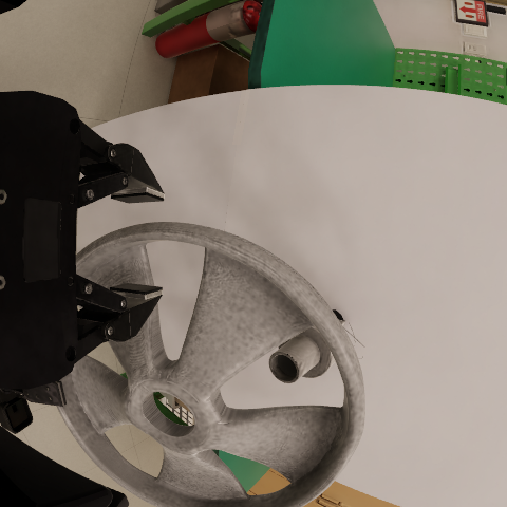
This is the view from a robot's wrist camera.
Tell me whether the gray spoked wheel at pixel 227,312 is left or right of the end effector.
right
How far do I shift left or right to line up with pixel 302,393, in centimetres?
10.0 centimetres to the right
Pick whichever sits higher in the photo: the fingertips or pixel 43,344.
the fingertips
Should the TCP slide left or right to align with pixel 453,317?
right
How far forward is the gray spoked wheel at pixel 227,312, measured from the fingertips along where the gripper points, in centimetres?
3.6 centimetres
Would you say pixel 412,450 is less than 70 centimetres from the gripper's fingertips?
yes
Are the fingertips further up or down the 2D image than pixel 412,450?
up
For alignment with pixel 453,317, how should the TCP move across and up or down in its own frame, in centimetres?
27.4 centimetres to the right, 8.3 centimetres down
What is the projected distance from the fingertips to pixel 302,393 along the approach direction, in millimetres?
239 millimetres
